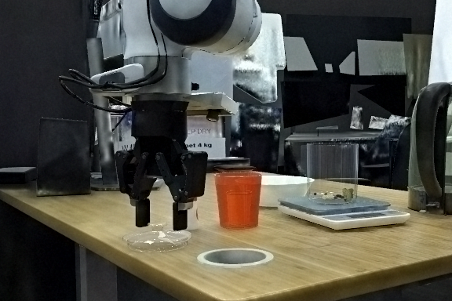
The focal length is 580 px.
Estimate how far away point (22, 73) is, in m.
1.675
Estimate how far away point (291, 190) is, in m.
1.096
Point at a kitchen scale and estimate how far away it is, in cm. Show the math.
Pixel: (381, 215)
Opposite edges: (283, 213), (406, 213)
Span in the image = 406 - 283 = 123 px
Physical span ~ 21.0 cm
Distance = focal length * physical span / span in the image = 580 * 21.0 / 123 = 99.0 cm
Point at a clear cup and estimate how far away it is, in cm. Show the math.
Pixel: (342, 186)
Opposite edges: (307, 173), (357, 173)
Span in the image = 357 - 307 = 50 px
Physical span ~ 8.5 cm
Distance = focal length * physical span / span in the image = 580 * 8.5 / 50 = 98.6 cm
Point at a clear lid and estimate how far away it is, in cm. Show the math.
Pixel: (169, 237)
Opposite edges: (122, 239), (191, 234)
Span in the image = sqrt((191 - 122)**2 + (239 - 234)**2) = 69 px
Physical span ~ 9.1 cm
Distance = focal length * physical span / span in the image = 580 * 9.1 / 69 = 76.5 cm
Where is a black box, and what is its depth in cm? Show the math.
Pixel: (58, 162)
Opposite edges: (63, 119), (63, 195)
Span in the image = 195 - 119 = 76 px
Physical span ~ 17.1 cm
Distance = focal length * physical span / span in the image = 580 * 17.1 / 76 = 130.5 cm
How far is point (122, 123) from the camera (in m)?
1.834
